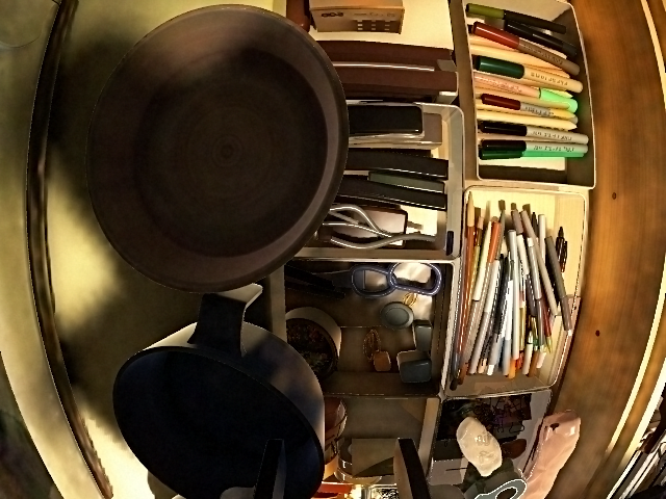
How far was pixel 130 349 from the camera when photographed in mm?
176

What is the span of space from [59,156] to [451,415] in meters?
0.483

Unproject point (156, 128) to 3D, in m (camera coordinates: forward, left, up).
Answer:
(0.144, 0.090, 0.062)

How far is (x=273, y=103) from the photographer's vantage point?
0.465 ft

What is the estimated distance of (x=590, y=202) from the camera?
1.061 feet

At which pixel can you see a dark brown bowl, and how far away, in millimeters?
(227, 115), 144 millimeters

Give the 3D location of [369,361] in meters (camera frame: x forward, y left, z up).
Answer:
(0.370, -0.043, -0.131)

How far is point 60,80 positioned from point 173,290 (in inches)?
6.81

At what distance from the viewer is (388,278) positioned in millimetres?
335

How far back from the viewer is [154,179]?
14.9cm

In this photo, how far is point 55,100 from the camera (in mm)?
154

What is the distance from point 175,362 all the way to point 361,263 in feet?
0.713

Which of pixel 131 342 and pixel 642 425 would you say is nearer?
pixel 131 342

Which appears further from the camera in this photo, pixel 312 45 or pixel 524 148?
pixel 524 148

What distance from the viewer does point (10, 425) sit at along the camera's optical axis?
11.1 cm

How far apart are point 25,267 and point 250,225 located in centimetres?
15.7

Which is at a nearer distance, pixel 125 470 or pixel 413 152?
pixel 125 470

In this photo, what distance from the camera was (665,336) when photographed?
0.653ft
